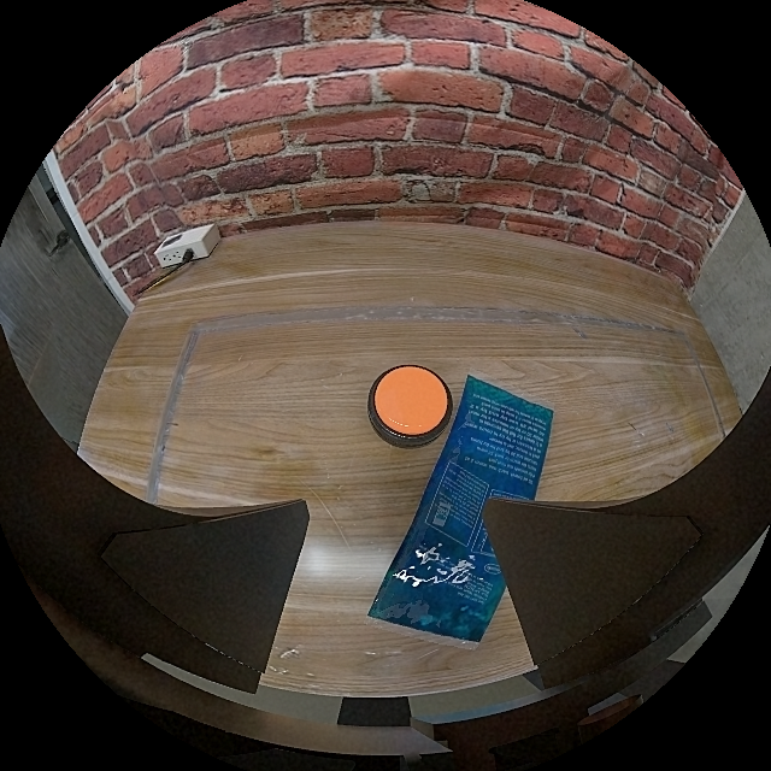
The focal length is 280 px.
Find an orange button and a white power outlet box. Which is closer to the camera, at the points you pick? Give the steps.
Orange button: pixel (400, 413), depth: about 26.8 cm
White power outlet box: pixel (189, 248), depth: about 42.7 cm
Comparison: 26.8 < 42.7
Closer to the camera: orange button
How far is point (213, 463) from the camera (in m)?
0.272
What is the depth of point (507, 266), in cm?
44.5
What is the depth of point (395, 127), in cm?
30.6
